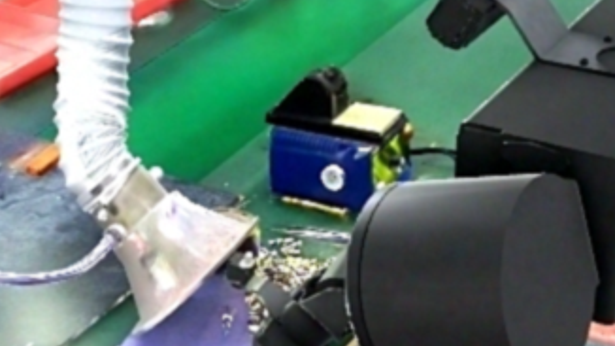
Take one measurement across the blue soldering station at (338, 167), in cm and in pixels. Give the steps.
Physical size ≈ 19.7 cm
Edges: (270, 171), (410, 163)
Size in pixels = √((410 - 270)² + (171 - 163)²) = 140 px
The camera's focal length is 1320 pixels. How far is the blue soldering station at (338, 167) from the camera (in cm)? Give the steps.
Depth = focal length × physical size / size in pixels = 1320 × 19.7 / 140 = 185.7 cm
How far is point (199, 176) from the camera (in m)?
1.922
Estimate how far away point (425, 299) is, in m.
0.737
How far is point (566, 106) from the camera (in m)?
0.827
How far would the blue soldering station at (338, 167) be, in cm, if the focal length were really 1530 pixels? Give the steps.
Depth = focal length × physical size / size in pixels = 1530 × 19.7 / 140 = 215.3 cm
